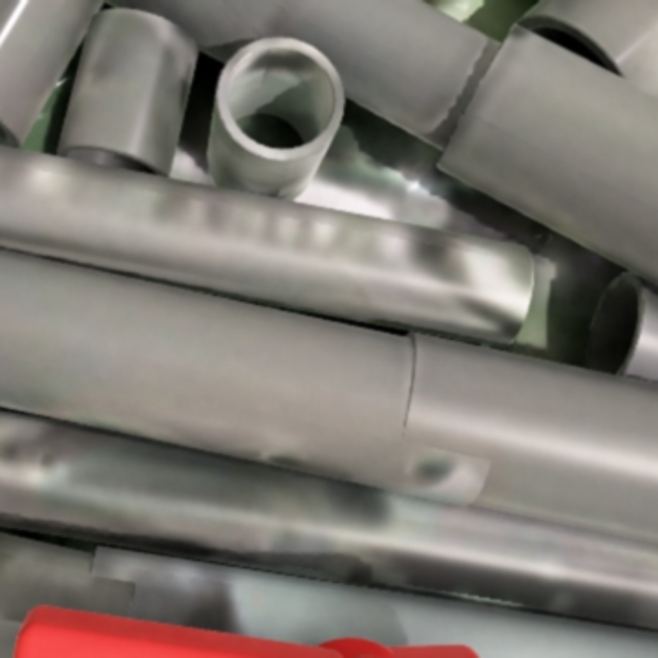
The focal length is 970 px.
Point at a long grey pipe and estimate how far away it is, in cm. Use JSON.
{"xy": [267, 392], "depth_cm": 14.7}
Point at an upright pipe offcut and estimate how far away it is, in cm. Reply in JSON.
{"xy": [297, 99], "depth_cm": 17.2}
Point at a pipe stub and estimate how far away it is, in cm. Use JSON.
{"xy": [114, 110], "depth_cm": 16.0}
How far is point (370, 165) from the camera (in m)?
0.18
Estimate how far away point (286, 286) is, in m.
0.16
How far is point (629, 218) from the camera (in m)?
0.15
